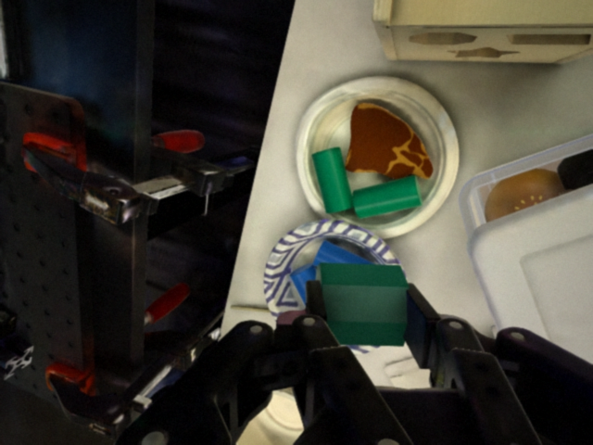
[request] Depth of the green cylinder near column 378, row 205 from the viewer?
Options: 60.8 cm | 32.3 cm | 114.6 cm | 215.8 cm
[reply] 32.3 cm
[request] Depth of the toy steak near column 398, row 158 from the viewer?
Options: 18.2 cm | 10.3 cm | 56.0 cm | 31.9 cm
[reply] 31.9 cm
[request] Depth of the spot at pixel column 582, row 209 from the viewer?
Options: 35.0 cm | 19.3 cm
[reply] 19.3 cm
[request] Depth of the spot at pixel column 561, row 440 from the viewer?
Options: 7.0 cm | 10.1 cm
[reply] 10.1 cm
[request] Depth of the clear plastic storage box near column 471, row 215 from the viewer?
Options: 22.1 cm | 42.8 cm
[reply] 22.1 cm
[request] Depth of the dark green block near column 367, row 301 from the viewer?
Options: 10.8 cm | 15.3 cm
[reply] 15.3 cm
